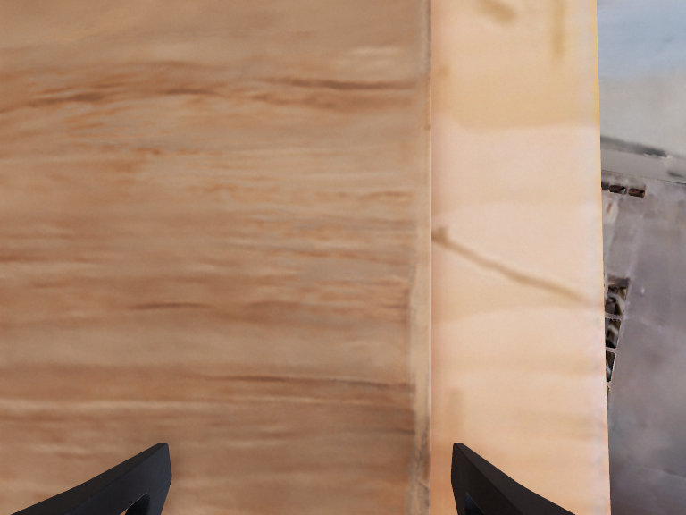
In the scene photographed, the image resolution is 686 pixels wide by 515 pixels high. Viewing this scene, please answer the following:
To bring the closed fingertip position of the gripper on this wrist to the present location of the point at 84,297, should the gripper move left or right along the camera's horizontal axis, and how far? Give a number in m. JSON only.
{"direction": "left", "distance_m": 0.087}

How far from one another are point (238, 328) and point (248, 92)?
0.088 meters

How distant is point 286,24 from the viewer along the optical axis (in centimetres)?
15.8

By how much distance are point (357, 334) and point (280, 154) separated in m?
0.071

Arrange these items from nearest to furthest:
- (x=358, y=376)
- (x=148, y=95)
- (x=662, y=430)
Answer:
1. (x=358, y=376)
2. (x=148, y=95)
3. (x=662, y=430)

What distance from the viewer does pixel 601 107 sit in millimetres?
938

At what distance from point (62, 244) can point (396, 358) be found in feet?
0.437

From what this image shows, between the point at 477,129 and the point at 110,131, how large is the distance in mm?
142

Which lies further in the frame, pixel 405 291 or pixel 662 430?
pixel 662 430

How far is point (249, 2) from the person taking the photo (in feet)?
0.529

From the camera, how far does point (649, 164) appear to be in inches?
35.93

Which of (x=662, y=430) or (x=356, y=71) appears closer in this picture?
(x=356, y=71)

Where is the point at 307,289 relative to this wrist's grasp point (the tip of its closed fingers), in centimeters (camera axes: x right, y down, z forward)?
(-0.2, -5.3, 1.4)

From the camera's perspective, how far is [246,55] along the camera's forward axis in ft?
0.522

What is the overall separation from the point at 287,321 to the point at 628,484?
0.869 m

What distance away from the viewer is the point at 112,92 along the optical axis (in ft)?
0.541

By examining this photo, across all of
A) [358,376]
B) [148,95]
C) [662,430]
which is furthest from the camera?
[662,430]

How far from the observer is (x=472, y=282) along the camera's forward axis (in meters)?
0.154

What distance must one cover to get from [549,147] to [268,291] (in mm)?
116

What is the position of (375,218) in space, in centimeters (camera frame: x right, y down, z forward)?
(1.1, -1.4, 14.7)

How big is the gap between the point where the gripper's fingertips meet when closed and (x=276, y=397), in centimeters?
2.4

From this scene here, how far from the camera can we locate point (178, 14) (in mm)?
165

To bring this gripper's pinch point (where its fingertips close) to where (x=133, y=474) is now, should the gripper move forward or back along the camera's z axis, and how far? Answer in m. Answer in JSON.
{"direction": "back", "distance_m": 0.023}

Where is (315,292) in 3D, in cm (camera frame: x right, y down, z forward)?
(-1.0, 1.2, 14.7)

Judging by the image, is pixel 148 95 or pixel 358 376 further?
pixel 148 95

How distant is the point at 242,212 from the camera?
15.3cm

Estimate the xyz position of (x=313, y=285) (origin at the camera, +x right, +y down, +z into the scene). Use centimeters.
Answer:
(-1.1, 1.0, 14.7)
